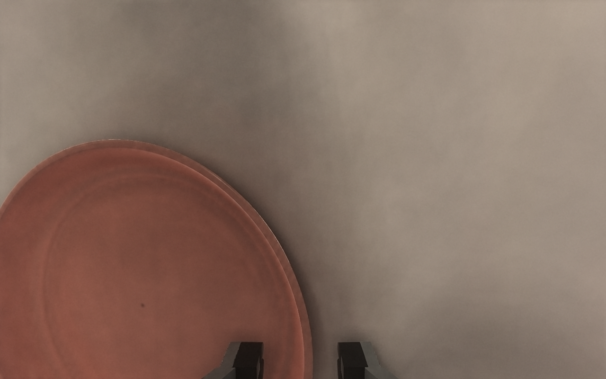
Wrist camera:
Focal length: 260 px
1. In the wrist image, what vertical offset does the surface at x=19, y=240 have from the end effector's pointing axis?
Up: 4.3 centimetres
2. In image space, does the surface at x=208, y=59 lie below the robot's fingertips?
No
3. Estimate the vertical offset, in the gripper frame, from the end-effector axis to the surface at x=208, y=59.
Up: 14.3 centimetres
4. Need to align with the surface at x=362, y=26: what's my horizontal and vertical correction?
Right: 2.9 centimetres, up: 15.2 centimetres
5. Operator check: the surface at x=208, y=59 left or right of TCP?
Left
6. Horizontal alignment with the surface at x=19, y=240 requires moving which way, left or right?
Left
